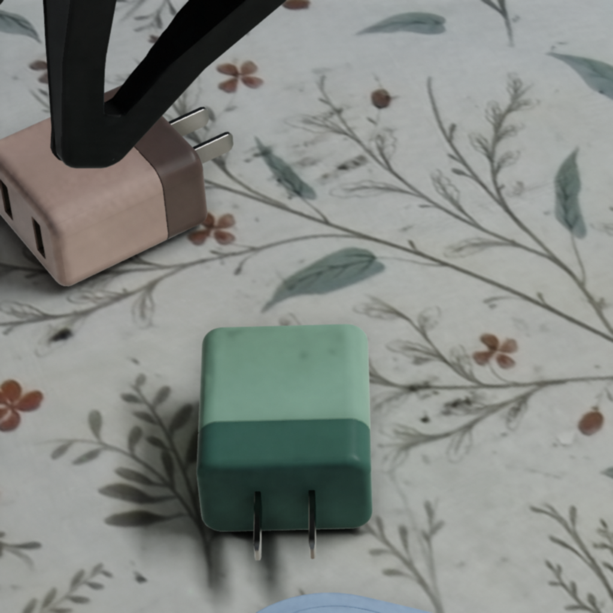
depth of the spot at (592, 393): 58 centimeters
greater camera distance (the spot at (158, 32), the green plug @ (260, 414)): The spot at (158, 32)
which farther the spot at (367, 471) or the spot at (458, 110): The spot at (458, 110)
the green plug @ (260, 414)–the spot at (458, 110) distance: 15 centimeters
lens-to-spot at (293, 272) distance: 61 centimeters
